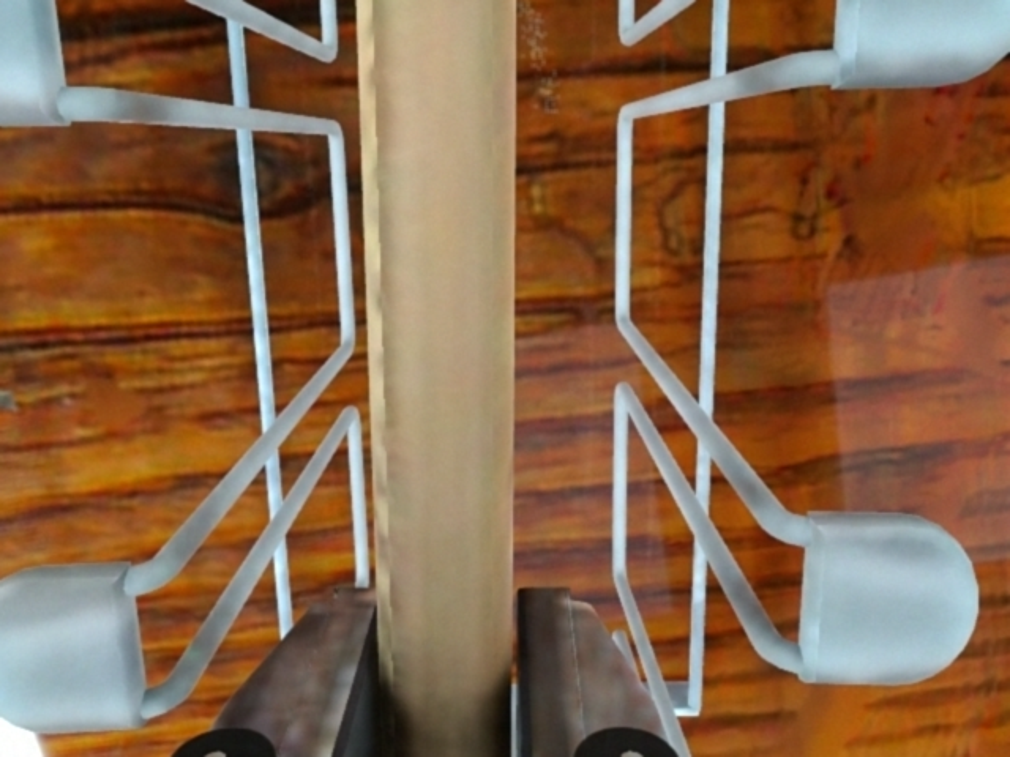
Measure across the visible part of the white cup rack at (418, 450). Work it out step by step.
Actual span ≈ 1.4 cm
Edge pixels: (369, 378), (514, 378)
Span in the image = 514 - 369 = 145 px
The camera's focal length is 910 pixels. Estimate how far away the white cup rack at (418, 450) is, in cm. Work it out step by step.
Depth = focal length × actual span / span in the image = 910 × 1.4 / 145 = 8.8 cm
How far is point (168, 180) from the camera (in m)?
0.289
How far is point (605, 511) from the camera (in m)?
0.320
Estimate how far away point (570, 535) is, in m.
0.322
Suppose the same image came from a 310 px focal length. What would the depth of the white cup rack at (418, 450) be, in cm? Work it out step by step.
Depth = focal length × actual span / span in the image = 310 × 1.4 / 145 = 3.0 cm
